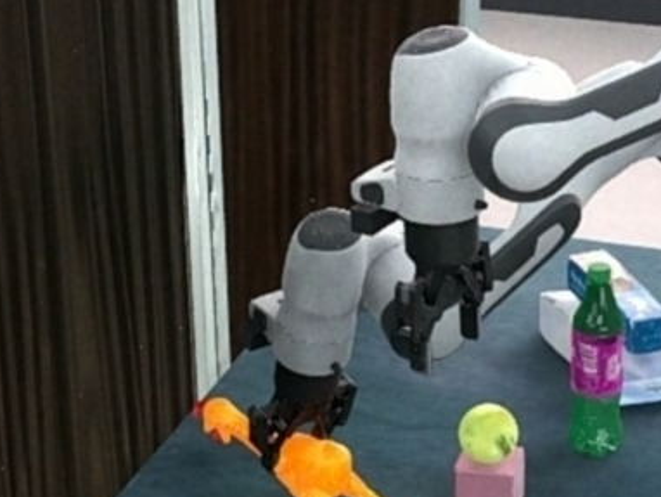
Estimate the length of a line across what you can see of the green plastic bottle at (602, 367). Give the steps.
Real span: about 6.1 cm
Edges: (571, 367), (622, 368)
Apparent span = sqrt((622 - 571)^2 + (368 - 367)^2) = 51 px
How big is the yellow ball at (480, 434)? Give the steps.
Real span: about 6.6 cm
Edges: (458, 434), (516, 434)
Apparent span = 516 - 458 = 58 px
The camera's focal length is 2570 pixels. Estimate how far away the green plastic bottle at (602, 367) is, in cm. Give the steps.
Distance = focal length * real span / apparent span = 2570 * 6.1 / 51 = 307.4 cm
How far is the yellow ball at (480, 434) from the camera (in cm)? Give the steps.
Distance = focal length * real span / apparent span = 2570 * 6.6 / 58 = 292.4 cm
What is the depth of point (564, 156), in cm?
237.9
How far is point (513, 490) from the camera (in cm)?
294.2
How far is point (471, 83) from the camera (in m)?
2.450
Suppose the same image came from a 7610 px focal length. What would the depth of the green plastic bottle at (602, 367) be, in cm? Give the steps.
Distance = focal length * real span / apparent span = 7610 * 6.1 / 51 = 910.2 cm
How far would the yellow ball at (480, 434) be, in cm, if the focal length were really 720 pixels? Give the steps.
Distance = focal length * real span / apparent span = 720 * 6.6 / 58 = 81.9 cm
